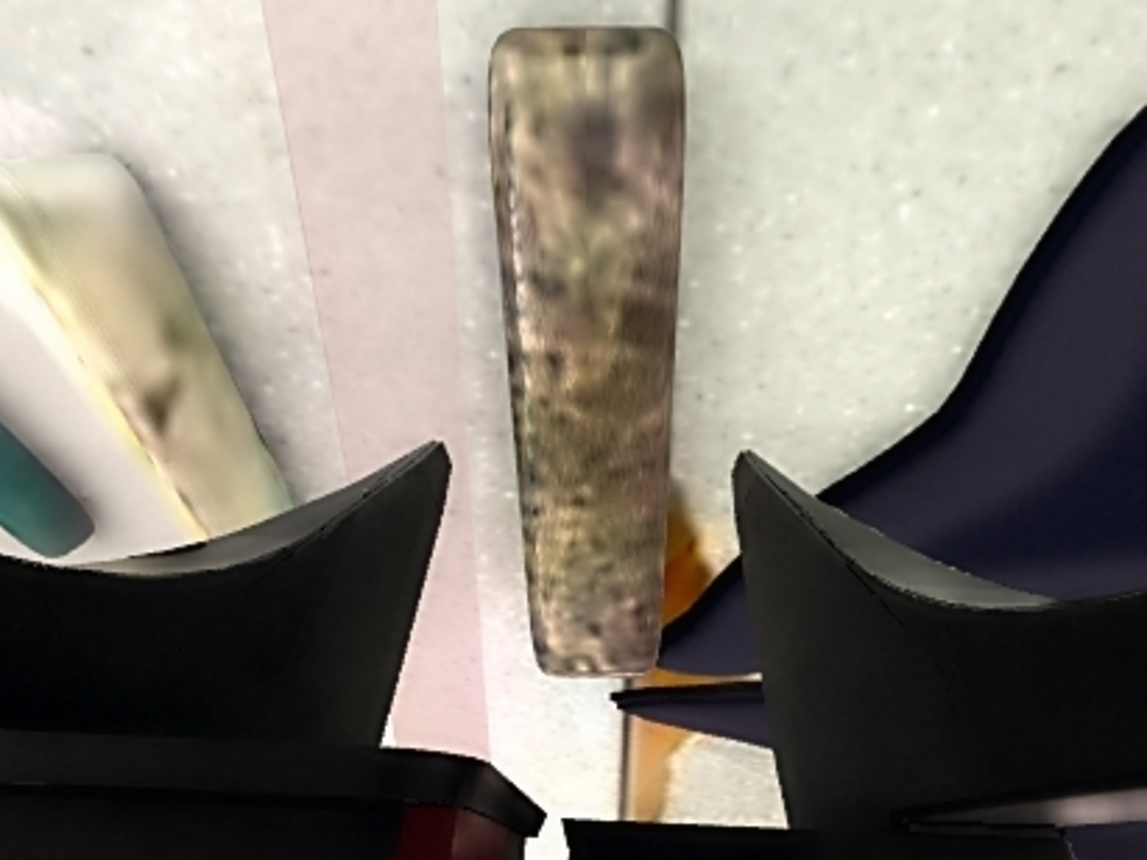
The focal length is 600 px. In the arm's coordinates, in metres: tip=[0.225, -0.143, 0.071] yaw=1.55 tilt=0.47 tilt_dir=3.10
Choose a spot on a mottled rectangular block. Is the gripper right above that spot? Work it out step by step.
Mottled rectangular block: pixel (562, 93)
Where the gripper would land: (594, 383)
Offset right in the picture ≈ -0.009 m
Offset up in the picture ≈ 0.075 m
Picture right, in the arm's axes = (cos(yaw), sin(yaw)) = (cos(1.55), sin(1.55)) = (0.021, 1.000)
Picture up, in the arm's axes = (-sin(yaw), cos(yaw)) = (-1.000, 0.021)
Move = offset right × picture right + offset up × picture up = -0.009 × (0.021, 1.000) + 0.075 × (-1.000, 0.021) = (-0.075, -0.007) m
Goal = tip + move = (0.225, -0.143) + (-0.075, -0.007) = (0.150, -0.150) m
Length of the move = √((-0.075)² + (-0.007)²) = 0.075 m
Lined up (within 0.02 m)? 0.075 ≥ 0.02, so no
